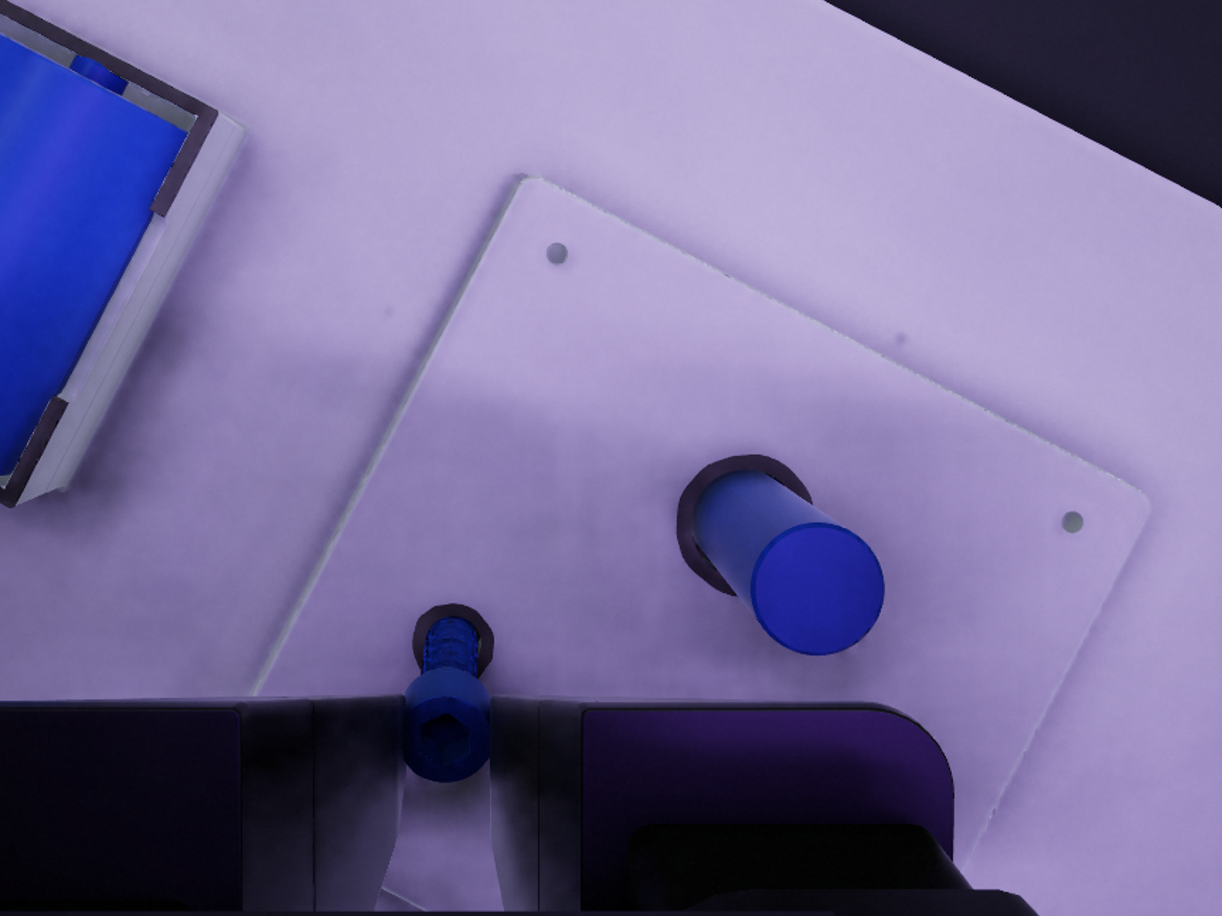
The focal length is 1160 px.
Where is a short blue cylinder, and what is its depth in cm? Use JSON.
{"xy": [833, 609], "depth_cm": 13.9}
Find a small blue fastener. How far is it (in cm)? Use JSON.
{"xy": [448, 726], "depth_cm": 15.8}
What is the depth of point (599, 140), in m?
0.188
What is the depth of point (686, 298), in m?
0.180
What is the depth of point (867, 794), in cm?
8.9
